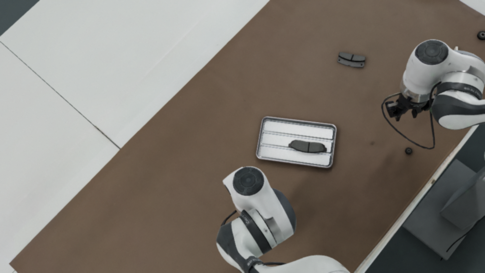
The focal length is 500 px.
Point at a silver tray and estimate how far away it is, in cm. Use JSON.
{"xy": [277, 137], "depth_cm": 158.2}
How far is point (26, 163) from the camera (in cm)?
164.1
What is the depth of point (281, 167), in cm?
155.5
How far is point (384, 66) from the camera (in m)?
1.643
